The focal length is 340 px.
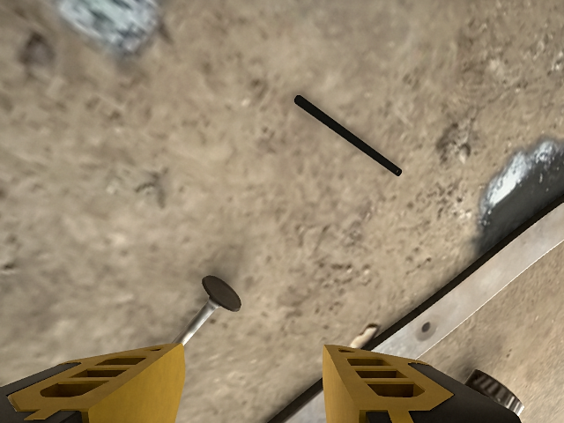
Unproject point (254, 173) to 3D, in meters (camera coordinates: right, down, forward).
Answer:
(-0.020, -0.028, 0.247)

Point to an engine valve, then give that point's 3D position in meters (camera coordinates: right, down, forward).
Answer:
(224,296), at (-0.042, 0.062, 0.244)

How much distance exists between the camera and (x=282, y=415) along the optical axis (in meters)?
0.335

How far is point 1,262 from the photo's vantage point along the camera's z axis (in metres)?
0.203

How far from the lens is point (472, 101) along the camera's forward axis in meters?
0.306

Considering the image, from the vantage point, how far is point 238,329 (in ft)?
0.946

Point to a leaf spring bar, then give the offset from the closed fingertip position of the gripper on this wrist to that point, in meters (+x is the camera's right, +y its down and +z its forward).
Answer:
(538, 229), offset (0.310, -0.033, 0.276)

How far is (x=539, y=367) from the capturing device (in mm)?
556

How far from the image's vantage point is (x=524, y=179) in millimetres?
373

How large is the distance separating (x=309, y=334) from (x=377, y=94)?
0.223 meters

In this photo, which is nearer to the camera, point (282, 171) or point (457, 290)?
point (282, 171)

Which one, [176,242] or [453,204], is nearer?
[176,242]

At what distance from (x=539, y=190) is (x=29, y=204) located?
487mm

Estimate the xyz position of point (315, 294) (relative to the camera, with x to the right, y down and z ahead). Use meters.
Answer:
(0.030, 0.076, 0.309)

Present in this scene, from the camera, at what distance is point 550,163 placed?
0.382 meters

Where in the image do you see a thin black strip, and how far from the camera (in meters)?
(343, 131), 0.261 meters

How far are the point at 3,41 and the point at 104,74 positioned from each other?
0.151ft

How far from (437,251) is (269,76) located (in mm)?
254

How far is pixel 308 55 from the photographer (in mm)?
234

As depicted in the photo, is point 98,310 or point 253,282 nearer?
point 98,310
